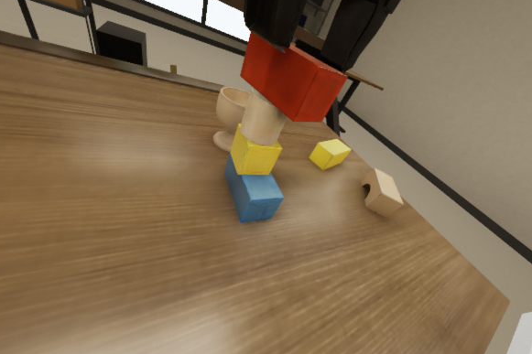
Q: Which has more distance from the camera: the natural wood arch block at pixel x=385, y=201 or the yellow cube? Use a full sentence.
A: Of the yellow cube and the natural wood arch block at pixel x=385, y=201, the more remote from the camera is the natural wood arch block.
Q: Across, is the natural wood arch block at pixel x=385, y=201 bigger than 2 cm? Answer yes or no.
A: yes
